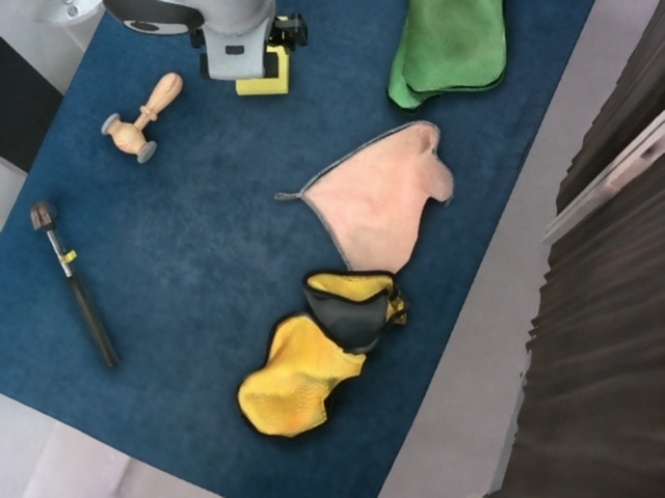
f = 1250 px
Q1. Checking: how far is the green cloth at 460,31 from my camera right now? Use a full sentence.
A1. The distance from the camera to the green cloth at 460,31 is 1.64 m.

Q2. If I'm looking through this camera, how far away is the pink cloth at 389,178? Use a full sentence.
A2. The camera is separated from the pink cloth at 389,178 by 1.61 m.

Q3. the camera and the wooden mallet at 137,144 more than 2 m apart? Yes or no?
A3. no

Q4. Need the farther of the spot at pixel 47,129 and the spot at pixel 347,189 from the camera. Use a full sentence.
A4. Of the spot at pixel 47,129 and the spot at pixel 347,189, the one sitting further away is the spot at pixel 47,129.

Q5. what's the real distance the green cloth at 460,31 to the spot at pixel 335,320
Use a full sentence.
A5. The real-world distance between the green cloth at 460,31 and the spot at pixel 335,320 is approximately 0.42 m.

